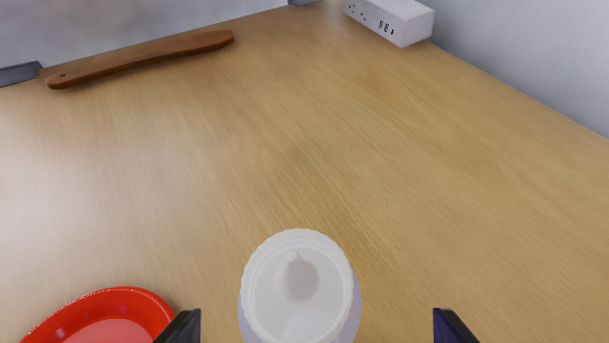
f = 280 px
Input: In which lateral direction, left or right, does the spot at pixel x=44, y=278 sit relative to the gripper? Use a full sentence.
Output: To center on the spot at pixel x=44, y=278, the arm must translate left.
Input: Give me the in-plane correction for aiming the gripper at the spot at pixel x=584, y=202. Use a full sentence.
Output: The lateral and vertical move bringing the gripper in line with the spot at pixel x=584, y=202 is 29.4 cm to the right and 2.0 cm up.
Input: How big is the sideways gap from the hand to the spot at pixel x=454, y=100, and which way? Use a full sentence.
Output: The lateral move that lines the hand up with the spot at pixel x=454, y=100 is 20.2 cm to the right.
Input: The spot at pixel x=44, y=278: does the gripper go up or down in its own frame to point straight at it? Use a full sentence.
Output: In gripper coordinates, pointing straight at the spot at pixel x=44, y=278 requires the gripper to move down.
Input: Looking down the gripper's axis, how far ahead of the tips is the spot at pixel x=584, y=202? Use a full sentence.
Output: The axial distance from the jaws to the spot at pixel x=584, y=202 is 20.1 cm.
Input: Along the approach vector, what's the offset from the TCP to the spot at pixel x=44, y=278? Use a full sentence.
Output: The remaining forward travel before the fingers are even with the spot at pixel x=44, y=278 is 14.4 cm.
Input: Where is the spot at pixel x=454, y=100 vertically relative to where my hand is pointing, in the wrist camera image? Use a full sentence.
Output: The TCP, moving up or down in the tool frame to center on the spot at pixel x=454, y=100, needs to go 15.9 cm up.
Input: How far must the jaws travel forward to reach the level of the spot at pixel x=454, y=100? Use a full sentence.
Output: The approach-axis offset between the TCP and the spot at pixel x=454, y=100 is 30.9 cm.
